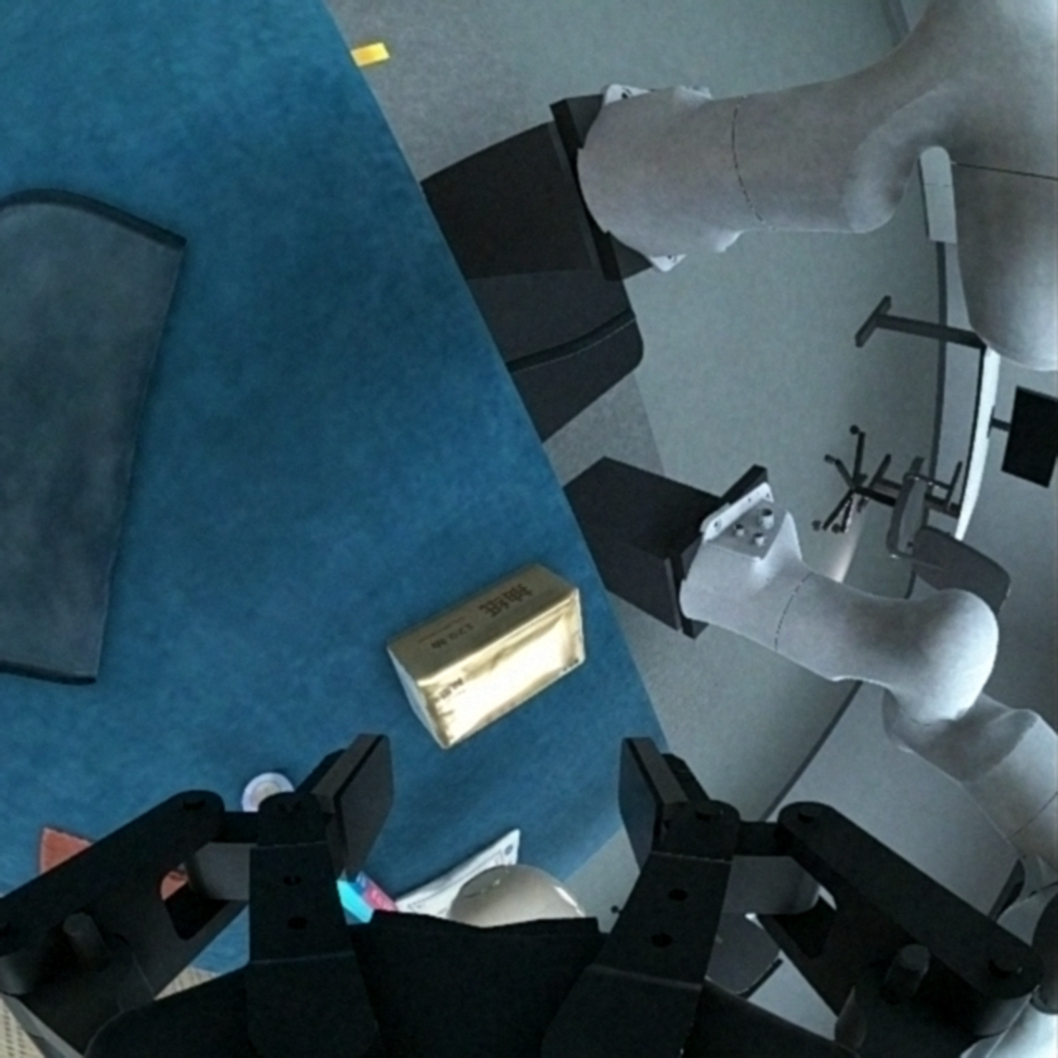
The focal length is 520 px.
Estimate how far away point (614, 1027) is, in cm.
3.1
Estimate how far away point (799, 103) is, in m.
0.218
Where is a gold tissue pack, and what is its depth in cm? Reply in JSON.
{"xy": [463, 678], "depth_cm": 39.5}
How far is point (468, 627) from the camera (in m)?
0.423
